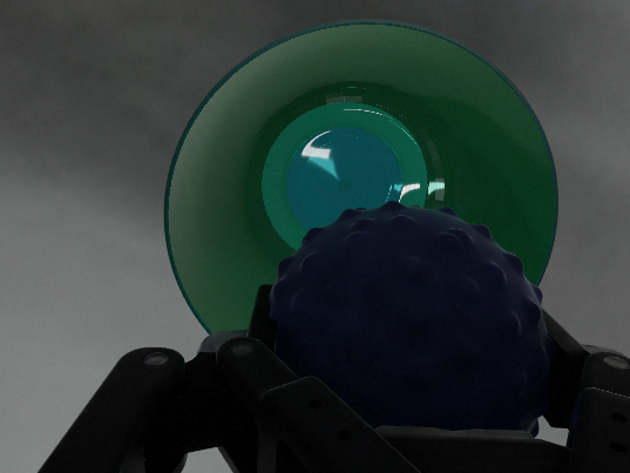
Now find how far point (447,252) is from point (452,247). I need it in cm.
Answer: 0.2 centimetres
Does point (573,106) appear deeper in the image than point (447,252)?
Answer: Yep
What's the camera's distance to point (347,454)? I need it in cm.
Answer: 7.7 centimetres
